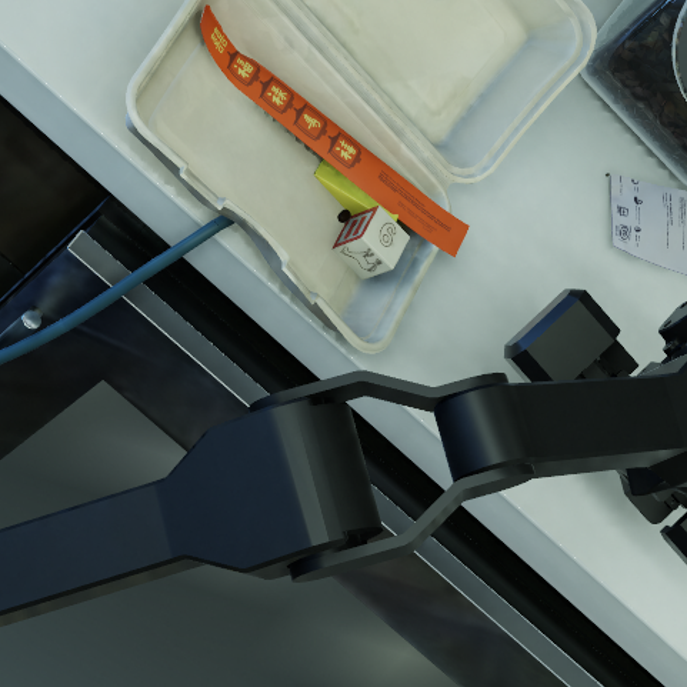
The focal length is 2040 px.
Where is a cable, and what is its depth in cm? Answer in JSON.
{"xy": [159, 262], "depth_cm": 123.1}
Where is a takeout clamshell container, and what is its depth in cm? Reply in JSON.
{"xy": [442, 27], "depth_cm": 136.1}
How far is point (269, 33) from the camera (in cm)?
125.7
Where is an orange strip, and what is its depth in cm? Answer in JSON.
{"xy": [326, 143], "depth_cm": 127.6}
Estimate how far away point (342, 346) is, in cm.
126.5
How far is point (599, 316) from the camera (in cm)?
121.5
